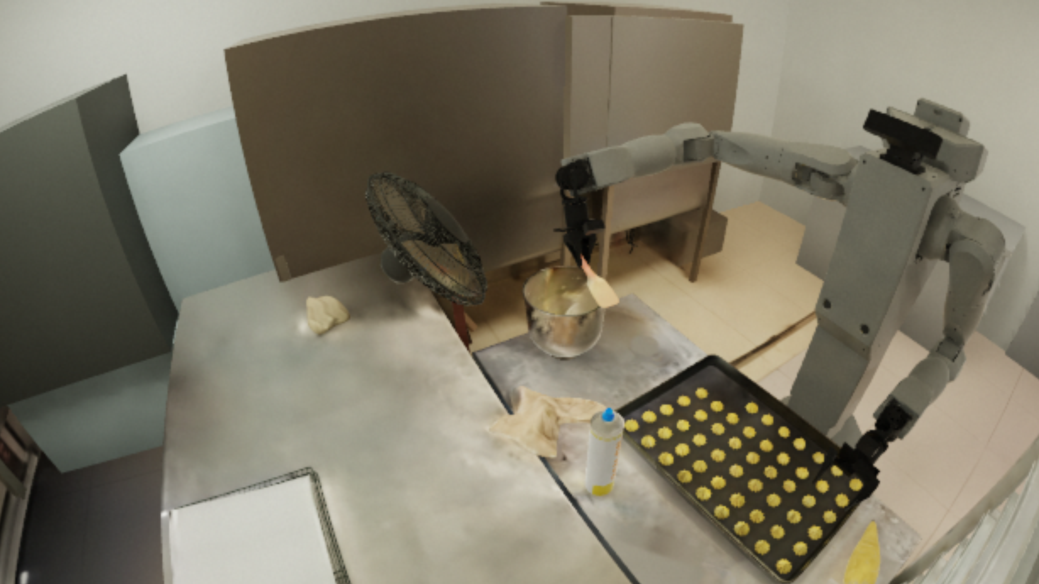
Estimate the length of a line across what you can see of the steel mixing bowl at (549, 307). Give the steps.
Physical span: about 26.1 cm
Edge pixels: (539, 271), (583, 351)
Span in pixels = sqrt((583 - 539)^2 + (351 - 271)^2) = 91 px
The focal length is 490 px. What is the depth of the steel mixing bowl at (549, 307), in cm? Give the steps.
Depth = focal length * physical span / span in pixels = 490 * 26.1 / 91 = 140.5 cm
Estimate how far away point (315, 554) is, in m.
0.802
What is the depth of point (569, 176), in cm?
111.2
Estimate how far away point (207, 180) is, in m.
1.634
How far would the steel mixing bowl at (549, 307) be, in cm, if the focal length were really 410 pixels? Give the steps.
Depth = focal length * physical span / span in pixels = 410 * 26.1 / 91 = 117.6 cm
